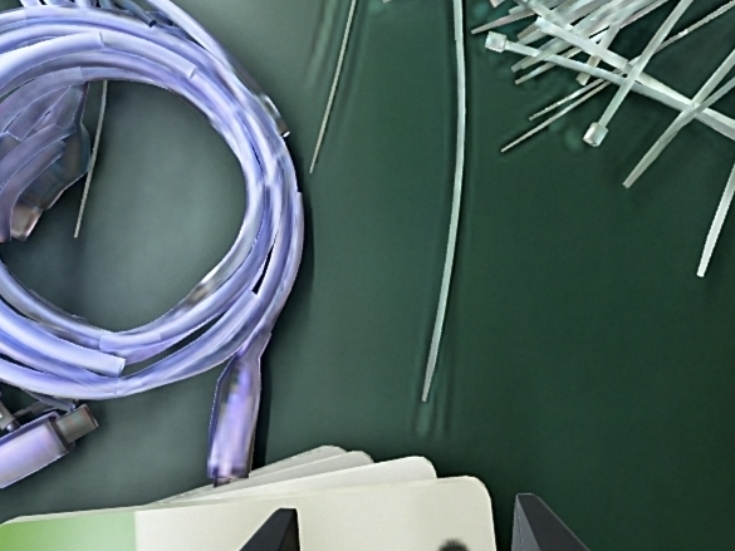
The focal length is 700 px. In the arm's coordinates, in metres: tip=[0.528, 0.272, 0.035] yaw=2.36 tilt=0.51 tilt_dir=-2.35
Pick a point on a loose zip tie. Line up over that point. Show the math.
Loose zip tie: pixel (440, 325)
Where the gripper would land: (406, 476)
Error right in the image ≈ 0.008 m
Error up in the image ≈ 0.032 m
Image right, in the arm's axes = (cos(yaw), sin(yaw)) = (cos(2.36), sin(2.36)) = (-0.710, 0.704)
Image up, in the arm's axes = (-sin(yaw), cos(yaw)) = (-0.704, -0.710)
Move = error right × image right + error up × image up = 0.008 × (-0.710, 0.704) + 0.032 × (-0.704, -0.710) = (-0.028, -0.017) m
Target = tip + move = (0.528, 0.272) + (-0.028, -0.017) = (0.500, 0.255) m
Distance to move = √((-0.028)² + (-0.017)²) = 0.033 m
Lined up to begin with (within 0.02 m)? 0.033 ≥ 0.02, so no
